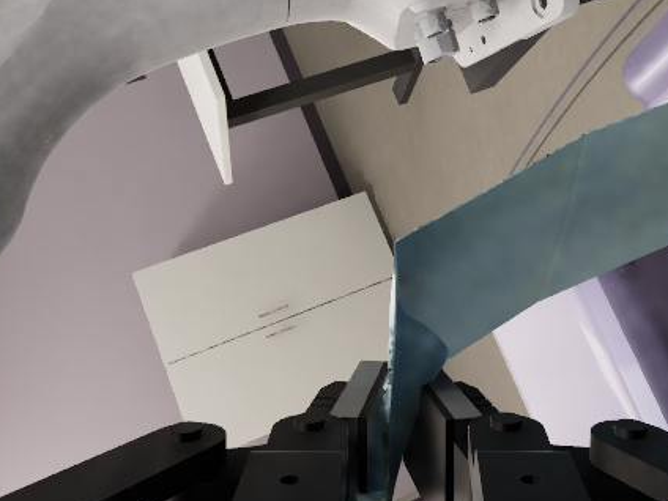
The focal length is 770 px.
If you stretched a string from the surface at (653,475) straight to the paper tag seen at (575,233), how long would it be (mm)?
Approx. 102 millimeters.
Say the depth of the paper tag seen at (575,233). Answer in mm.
Approx. 199 millimeters.
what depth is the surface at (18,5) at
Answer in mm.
Approx. 307 millimeters.
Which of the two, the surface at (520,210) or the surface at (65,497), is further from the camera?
The surface at (520,210).
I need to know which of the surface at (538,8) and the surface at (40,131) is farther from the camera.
The surface at (538,8).
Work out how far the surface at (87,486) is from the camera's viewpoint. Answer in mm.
Approx. 104 millimeters.
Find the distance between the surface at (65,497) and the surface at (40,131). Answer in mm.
Approx. 270 millimeters.
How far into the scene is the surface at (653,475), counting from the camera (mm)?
Approx. 105 millimeters.
